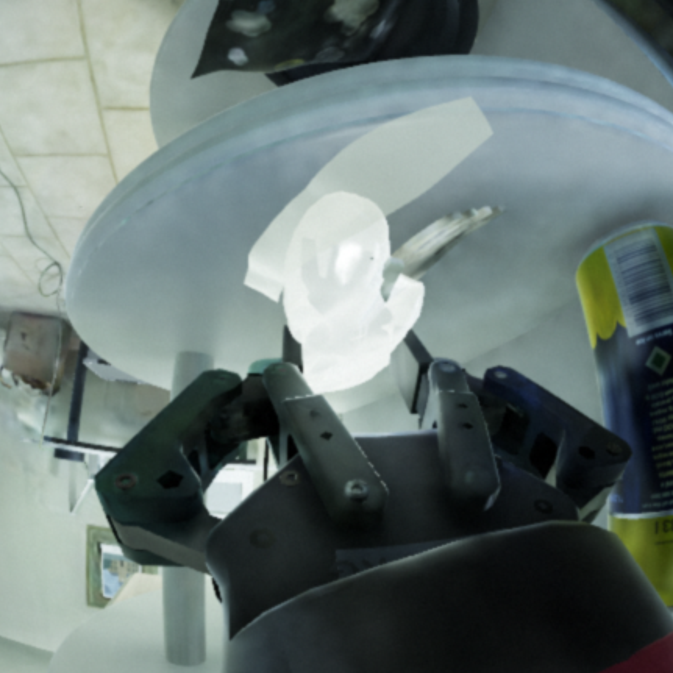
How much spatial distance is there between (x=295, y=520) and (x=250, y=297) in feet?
0.42

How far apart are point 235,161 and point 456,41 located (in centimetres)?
26.2

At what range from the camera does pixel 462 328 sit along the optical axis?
0.771 ft

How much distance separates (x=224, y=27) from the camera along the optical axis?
0.18 metres

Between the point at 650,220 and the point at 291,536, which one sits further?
the point at 650,220

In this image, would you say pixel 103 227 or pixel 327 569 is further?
pixel 103 227

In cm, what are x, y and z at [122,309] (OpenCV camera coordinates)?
(-11.7, -1.3, 19.2)

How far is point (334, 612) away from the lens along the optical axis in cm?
3.6

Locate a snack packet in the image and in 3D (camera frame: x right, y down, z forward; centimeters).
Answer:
(327, 7), at (0.1, -21.8, 19.5)

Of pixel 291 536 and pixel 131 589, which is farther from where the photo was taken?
pixel 131 589

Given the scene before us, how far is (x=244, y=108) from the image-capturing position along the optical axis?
95mm

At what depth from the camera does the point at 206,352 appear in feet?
0.88

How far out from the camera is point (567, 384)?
0.21m

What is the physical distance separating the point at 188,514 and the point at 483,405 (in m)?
0.10

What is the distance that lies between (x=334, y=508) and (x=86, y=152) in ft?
3.45

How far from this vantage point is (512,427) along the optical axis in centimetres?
12.6

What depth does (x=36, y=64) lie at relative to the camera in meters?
0.48

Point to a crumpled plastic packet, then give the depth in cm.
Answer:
(330, 266), 9.1 cm

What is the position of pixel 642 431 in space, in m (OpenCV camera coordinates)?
(0.108, 0.035, 0.105)
